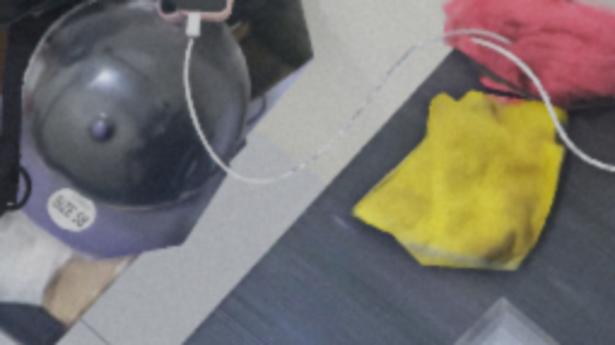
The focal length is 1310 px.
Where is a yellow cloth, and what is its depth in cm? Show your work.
Location: (493, 199)
Opposite edges: (419, 261), (530, 101)
Apparent size = sqrt((530 - 419)**2 + (261 - 101)**2) = 195 px
True size ~ 14.8 cm
Depth = focal length * true size / apparent size = 1310 * 14.8 / 195 = 99.4 cm
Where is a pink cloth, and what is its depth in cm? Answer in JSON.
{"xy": [514, 18], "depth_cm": 97.2}
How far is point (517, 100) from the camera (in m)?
0.967
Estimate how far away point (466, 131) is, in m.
0.953
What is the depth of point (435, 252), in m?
0.927
